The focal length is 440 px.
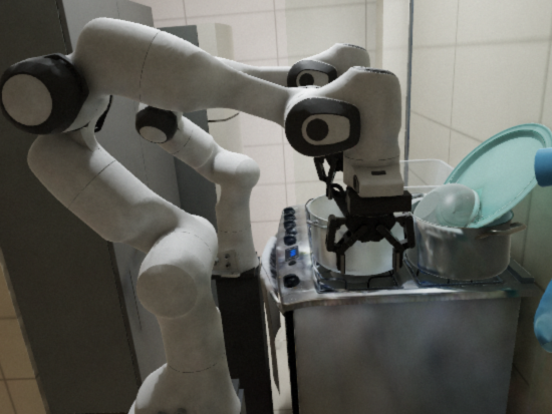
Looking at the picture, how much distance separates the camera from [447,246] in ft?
3.60

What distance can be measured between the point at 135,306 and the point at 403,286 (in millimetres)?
1162

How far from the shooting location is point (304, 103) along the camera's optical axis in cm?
64.0

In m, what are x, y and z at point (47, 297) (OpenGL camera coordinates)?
(-0.908, -0.360, -1.738)

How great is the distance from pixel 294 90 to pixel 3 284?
5.069 feet

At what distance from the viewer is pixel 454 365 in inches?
47.09

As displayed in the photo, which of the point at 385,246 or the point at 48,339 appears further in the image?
the point at 48,339

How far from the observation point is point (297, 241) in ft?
4.96

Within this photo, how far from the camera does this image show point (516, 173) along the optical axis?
3.570 ft

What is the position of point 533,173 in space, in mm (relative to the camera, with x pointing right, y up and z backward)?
(600, 77, -1036)

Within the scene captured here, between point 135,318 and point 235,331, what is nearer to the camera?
point 235,331

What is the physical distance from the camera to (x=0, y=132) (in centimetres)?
152.8

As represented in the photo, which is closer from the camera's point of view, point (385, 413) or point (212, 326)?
point (212, 326)

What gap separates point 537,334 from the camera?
0.72 metres

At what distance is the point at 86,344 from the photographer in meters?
1.81

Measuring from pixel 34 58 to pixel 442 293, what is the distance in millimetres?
1011

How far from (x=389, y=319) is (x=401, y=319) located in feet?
0.10
